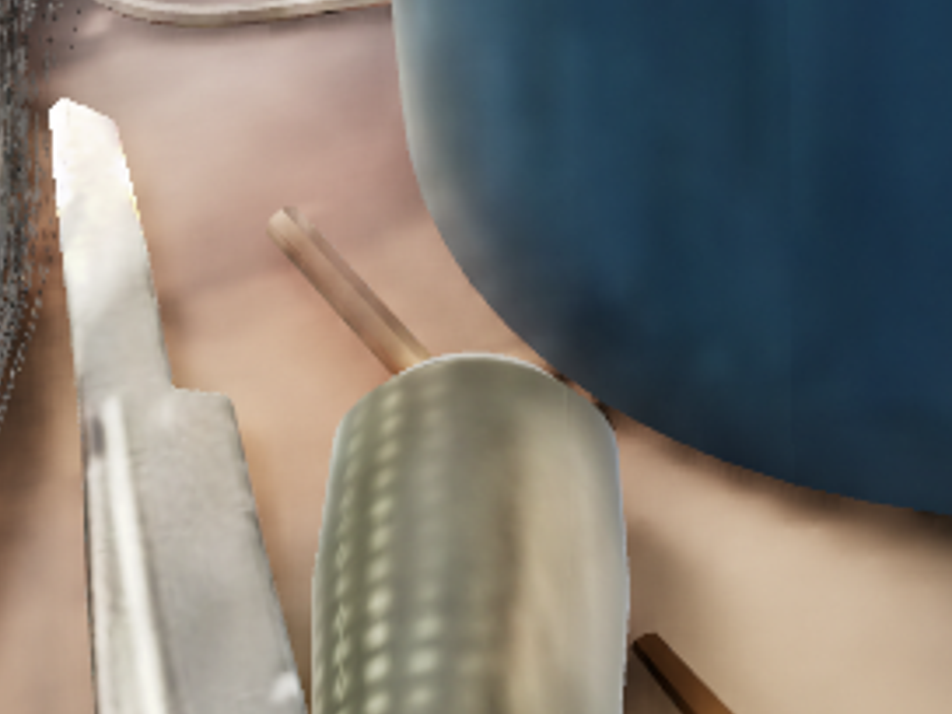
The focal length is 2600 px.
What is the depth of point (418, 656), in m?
0.257
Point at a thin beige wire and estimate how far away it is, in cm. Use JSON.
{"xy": [260, 12], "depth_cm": 36.7}
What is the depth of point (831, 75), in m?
0.249
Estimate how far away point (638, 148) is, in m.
0.272
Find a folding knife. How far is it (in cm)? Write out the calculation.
Location: (169, 565)
Edges: (87, 594), (270, 570)
Apparent size = √((270 − 87)² + (594 − 570)²) = 185 px
Real size ≈ 2.1 cm
Depth = focal length × real size ÷ apparent size = 2600 × 2.1 ÷ 185 = 29.5 cm
